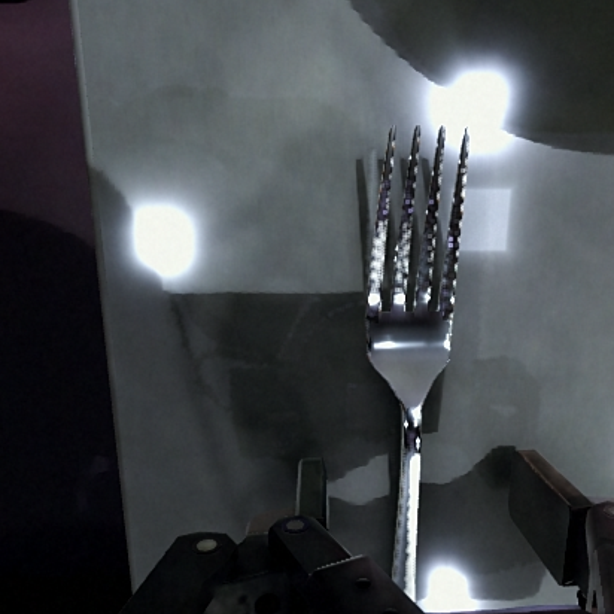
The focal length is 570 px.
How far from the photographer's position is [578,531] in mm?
124

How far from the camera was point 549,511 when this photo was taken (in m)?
0.135

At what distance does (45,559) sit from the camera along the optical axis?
301 millimetres

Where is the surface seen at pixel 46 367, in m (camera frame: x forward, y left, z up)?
(0.288, 0.129, -0.032)

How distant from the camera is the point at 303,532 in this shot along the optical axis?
11.3 cm

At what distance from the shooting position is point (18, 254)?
282mm

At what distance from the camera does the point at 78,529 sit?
0.299m

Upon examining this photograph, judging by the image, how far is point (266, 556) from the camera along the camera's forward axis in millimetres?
114

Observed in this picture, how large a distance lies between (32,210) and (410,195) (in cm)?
20.2

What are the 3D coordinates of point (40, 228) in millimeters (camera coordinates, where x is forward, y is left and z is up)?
(280, 123, 33)

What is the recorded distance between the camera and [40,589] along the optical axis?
0.951 feet

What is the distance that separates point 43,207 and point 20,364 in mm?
77
